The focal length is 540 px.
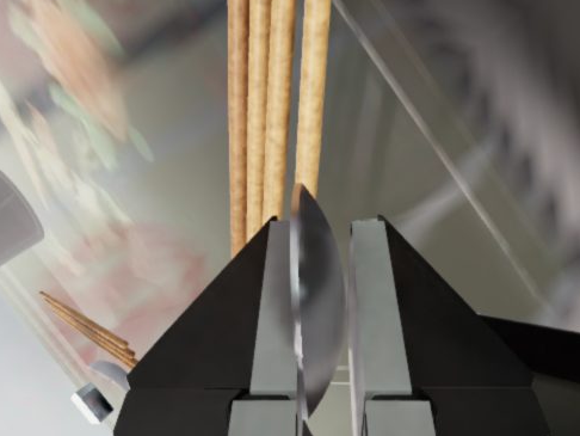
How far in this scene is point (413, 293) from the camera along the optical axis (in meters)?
0.083

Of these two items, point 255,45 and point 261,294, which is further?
point 255,45

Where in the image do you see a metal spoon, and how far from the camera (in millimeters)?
[326,320], 78 millimeters

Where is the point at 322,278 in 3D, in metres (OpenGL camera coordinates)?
(0.005, -0.009, -0.076)

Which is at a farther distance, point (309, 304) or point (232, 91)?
point (232, 91)

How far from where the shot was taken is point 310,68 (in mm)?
131

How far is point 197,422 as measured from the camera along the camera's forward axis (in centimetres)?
6.7

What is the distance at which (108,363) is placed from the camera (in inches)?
23.97

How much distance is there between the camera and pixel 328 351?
3.27 inches

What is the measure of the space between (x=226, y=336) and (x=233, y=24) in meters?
0.093

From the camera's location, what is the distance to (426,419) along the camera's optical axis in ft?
0.215

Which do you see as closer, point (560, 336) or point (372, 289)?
point (372, 289)

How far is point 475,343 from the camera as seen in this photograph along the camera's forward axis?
0.246 feet

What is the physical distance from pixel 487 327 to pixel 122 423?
5.1 cm

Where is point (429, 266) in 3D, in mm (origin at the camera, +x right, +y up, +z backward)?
(23, -8, -88)

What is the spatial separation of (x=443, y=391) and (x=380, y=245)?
2.9 cm

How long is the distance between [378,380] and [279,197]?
11.2 cm

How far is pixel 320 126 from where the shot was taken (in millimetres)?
146
